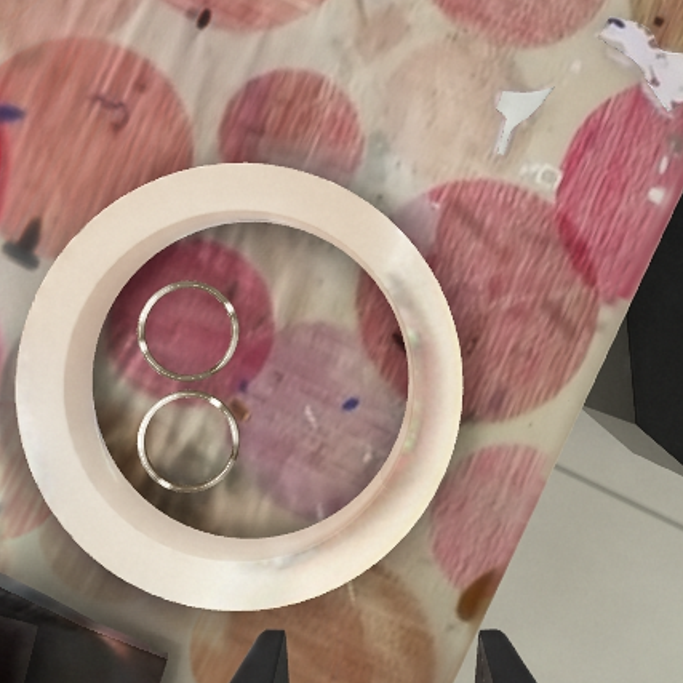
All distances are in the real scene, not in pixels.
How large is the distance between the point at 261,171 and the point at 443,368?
61mm

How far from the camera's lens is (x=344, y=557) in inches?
7.22

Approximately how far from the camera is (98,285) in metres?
0.18

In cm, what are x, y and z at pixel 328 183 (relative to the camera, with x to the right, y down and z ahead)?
(-0.3, -3.6, 18.2)

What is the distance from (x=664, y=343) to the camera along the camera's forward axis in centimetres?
70.1

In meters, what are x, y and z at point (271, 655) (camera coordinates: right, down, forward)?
(-0.009, 0.039, 0.104)

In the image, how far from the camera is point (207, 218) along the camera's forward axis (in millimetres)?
188

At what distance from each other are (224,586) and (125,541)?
24 millimetres

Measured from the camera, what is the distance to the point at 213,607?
7.26 inches

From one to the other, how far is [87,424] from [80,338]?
2.1cm

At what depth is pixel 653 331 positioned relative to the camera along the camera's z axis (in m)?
0.70

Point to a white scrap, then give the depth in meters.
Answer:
(669,83), 0.197 meters

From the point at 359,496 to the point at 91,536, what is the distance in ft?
0.20

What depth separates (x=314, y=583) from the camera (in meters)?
0.18

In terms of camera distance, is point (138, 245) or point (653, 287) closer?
point (138, 245)

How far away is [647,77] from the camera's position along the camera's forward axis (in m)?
0.20

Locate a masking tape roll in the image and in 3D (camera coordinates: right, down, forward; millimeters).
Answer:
(378, 245), at (8, -22, 182)

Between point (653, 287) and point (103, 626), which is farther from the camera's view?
point (653, 287)

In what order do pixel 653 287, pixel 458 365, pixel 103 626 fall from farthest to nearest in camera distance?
pixel 653 287
pixel 103 626
pixel 458 365
